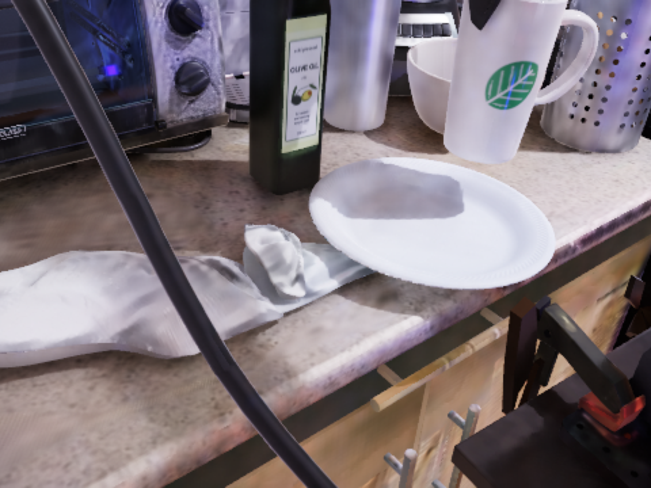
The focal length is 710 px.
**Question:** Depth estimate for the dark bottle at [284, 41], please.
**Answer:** ~0.596 metres

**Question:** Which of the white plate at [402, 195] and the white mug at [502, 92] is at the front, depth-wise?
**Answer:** the white mug

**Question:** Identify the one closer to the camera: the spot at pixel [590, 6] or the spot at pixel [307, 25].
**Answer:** the spot at pixel [307, 25]

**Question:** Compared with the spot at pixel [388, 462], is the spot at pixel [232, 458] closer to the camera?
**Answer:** yes

